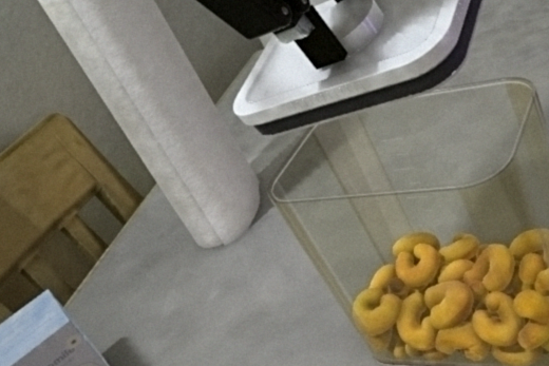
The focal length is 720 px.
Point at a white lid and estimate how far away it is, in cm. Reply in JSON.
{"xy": [398, 56], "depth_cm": 37.5}
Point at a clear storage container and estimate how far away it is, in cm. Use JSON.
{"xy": [483, 210], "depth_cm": 36.1}
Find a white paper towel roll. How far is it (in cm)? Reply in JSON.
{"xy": [185, 140], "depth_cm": 65.4}
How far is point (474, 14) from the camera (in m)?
0.40
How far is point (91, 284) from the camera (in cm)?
73.9
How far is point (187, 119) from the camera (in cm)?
65.9
